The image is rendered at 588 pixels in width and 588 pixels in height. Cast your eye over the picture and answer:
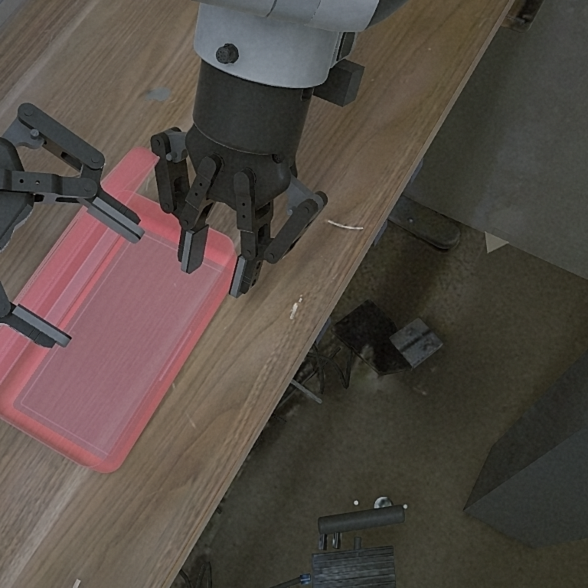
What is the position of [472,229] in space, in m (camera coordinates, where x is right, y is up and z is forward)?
(0.397, 0.144, 1.564)

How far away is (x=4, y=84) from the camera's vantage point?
27.68 inches

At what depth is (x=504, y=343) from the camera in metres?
1.457

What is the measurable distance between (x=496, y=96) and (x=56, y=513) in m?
0.966

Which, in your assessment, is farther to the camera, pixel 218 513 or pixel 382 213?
pixel 218 513

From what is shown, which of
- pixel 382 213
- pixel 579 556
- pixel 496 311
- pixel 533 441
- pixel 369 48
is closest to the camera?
pixel 382 213

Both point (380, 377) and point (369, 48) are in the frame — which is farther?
point (380, 377)

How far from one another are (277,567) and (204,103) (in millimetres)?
1086

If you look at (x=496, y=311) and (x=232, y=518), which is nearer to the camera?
(x=232, y=518)

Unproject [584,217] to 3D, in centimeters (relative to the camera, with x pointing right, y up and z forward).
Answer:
(54.8, 14.5, 132.3)

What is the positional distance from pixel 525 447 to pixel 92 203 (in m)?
0.694

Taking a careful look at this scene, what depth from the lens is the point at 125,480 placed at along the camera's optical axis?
1.778 ft

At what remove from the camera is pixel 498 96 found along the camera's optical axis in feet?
3.855

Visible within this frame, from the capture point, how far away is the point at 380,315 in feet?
4.835

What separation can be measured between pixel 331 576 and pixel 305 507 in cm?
38.6

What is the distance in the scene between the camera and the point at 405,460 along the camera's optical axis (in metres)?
1.382

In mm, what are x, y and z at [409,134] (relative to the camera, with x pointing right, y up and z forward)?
(106, 146, 642)

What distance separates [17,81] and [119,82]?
0.105 metres

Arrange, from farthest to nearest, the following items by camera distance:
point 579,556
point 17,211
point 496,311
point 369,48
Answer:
point 496,311
point 579,556
point 369,48
point 17,211

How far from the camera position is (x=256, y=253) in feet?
1.666

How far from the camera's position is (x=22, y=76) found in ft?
2.313

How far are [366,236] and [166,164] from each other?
0.189 m

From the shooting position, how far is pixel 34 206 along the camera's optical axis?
645mm
